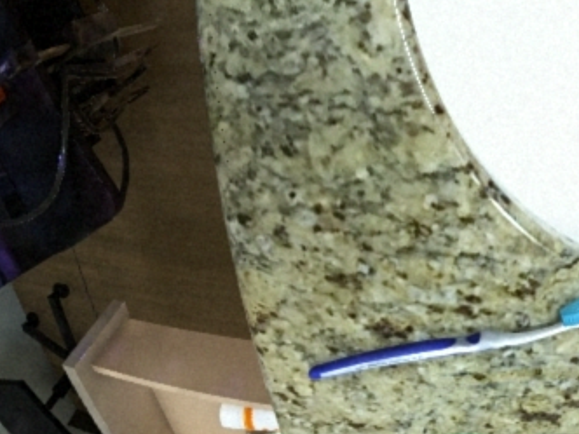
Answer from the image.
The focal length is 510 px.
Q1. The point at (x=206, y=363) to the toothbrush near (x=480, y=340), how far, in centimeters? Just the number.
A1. 34.1

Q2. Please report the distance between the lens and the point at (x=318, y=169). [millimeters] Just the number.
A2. 252

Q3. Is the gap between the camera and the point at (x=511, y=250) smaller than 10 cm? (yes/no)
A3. no

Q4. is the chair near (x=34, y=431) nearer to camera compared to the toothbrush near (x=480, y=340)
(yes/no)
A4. no

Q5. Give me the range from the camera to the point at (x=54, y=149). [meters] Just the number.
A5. 0.462

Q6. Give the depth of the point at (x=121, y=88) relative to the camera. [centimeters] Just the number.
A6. 59.2

